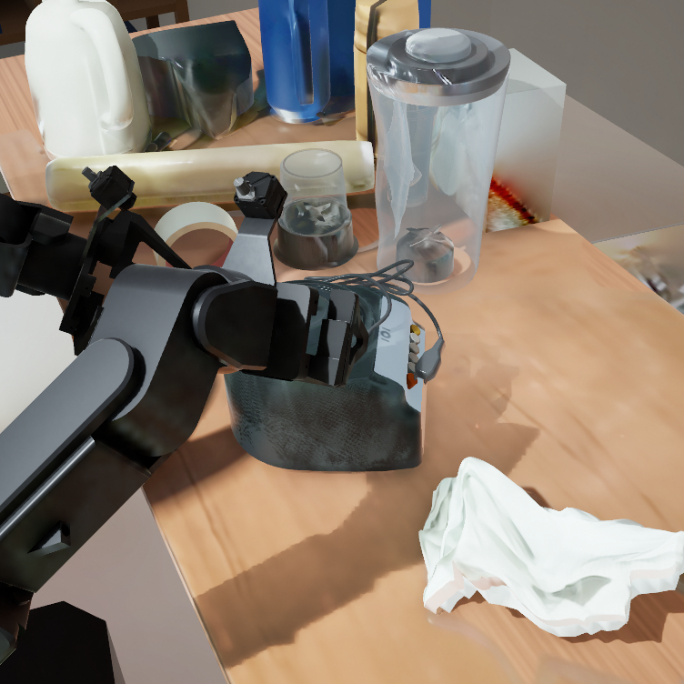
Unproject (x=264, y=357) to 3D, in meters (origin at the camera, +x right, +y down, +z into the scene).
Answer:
(-0.051, 0.010, 0.629)

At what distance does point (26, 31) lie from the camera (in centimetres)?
121.8

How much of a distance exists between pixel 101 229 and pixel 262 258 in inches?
9.55

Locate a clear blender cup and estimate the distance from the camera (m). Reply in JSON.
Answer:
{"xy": [313, 213], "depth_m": 1.056}

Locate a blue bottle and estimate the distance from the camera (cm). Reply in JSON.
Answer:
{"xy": [299, 95], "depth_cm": 130.8}

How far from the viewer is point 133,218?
0.874 metres

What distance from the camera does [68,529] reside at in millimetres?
558

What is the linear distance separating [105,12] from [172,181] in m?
0.246

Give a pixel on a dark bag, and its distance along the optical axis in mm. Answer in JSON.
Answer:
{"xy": [202, 75], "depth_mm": 1322}

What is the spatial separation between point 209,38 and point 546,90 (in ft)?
1.746

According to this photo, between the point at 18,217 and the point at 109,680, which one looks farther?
the point at 109,680

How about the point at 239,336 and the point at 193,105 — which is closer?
the point at 239,336

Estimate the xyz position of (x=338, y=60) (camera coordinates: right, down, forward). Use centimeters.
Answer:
(-0.5, -41.4, 140.3)

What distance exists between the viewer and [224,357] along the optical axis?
591 millimetres

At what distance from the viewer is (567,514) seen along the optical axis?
772mm

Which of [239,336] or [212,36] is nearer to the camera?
[239,336]

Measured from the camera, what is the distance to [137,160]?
1.171 metres

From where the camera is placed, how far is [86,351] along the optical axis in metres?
0.555

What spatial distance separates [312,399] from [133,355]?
272 millimetres

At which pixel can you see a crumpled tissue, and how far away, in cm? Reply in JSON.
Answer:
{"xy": [507, 550], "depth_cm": 73.0}

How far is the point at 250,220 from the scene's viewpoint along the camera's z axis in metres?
0.673

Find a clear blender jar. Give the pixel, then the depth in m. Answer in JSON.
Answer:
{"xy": [423, 85], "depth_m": 0.878}
